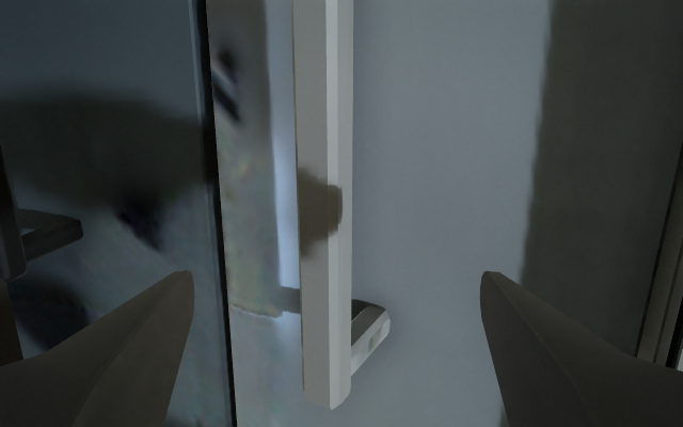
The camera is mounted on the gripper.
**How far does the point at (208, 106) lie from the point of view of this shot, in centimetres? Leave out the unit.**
18.1

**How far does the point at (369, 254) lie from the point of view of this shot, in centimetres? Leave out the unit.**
16.5

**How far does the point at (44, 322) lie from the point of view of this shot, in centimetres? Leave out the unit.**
26.0

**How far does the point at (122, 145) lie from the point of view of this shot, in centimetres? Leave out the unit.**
19.9

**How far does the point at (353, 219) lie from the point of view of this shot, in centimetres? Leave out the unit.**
16.4

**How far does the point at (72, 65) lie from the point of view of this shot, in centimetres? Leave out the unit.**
19.8

